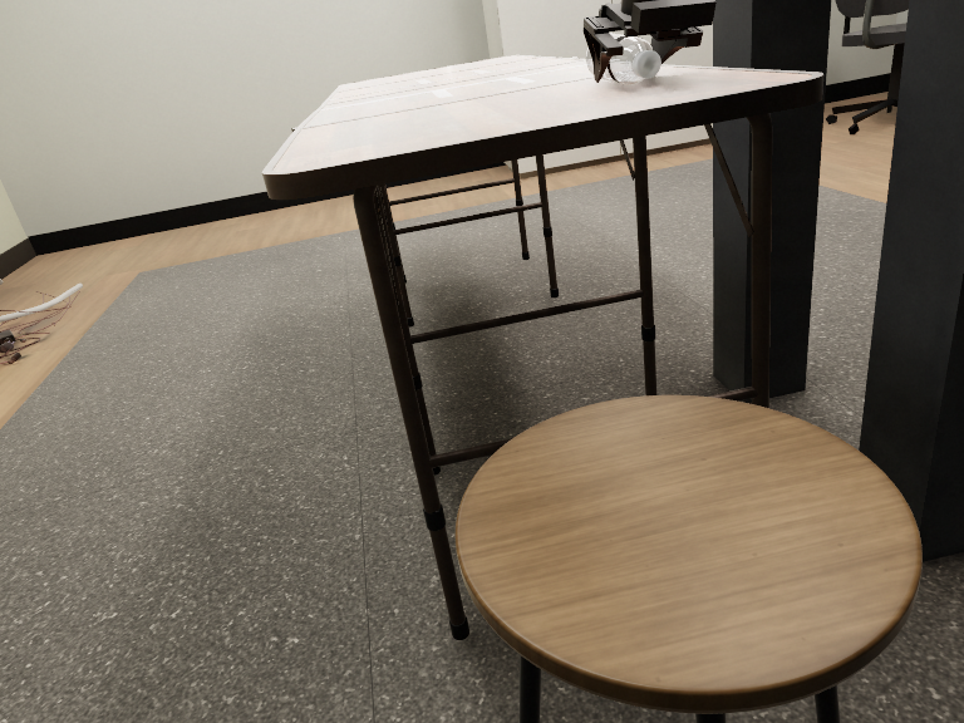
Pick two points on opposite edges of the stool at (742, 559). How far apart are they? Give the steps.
Real size ≈ 31.5 cm
Edges: (458, 559), (922, 559)
Size in pixels = 922 - 458 = 464 px
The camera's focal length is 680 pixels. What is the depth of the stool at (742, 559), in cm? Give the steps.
Distance from the camera = focal length · real size / size in pixels = 680 · 31.5 / 464 = 46.2 cm
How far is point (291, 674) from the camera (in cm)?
99.0
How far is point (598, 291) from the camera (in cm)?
214.8
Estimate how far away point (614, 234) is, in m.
2.667
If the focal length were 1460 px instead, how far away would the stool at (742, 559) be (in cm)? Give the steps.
Distance from the camera = focal length · real size / size in pixels = 1460 · 31.5 / 464 = 99.1 cm
